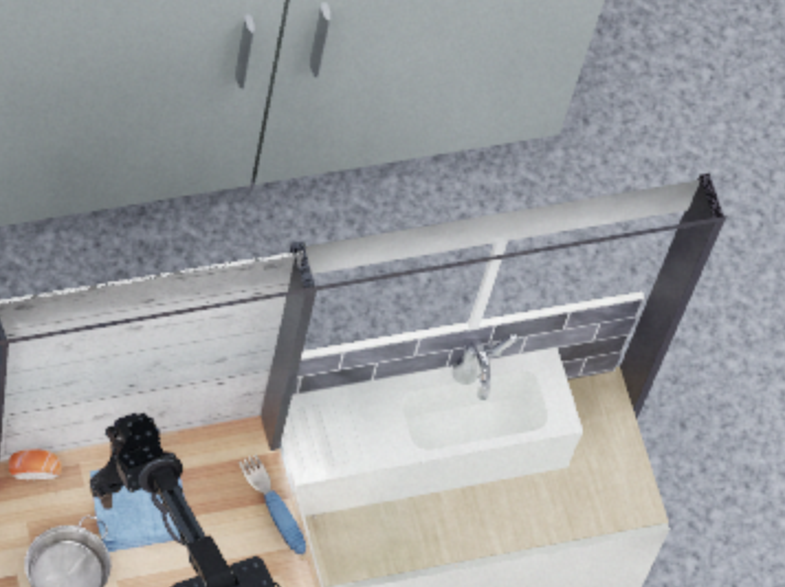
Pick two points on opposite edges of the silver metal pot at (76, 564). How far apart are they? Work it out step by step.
True size: about 9.6 cm
Edges: (26, 574), (109, 559)
Size in the image = sqrt((109 - 26)^2 + (574 - 559)^2) = 84 px
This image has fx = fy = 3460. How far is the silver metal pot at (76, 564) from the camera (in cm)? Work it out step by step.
Distance = focal length * true size / size in the image = 3460 * 9.6 / 84 = 395.4 cm
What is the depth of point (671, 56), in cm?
502.6
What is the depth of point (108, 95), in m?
4.462
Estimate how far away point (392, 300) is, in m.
4.781
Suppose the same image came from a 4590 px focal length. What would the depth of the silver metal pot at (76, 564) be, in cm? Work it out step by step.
Distance = focal length * true size / size in the image = 4590 * 9.6 / 84 = 524.6 cm
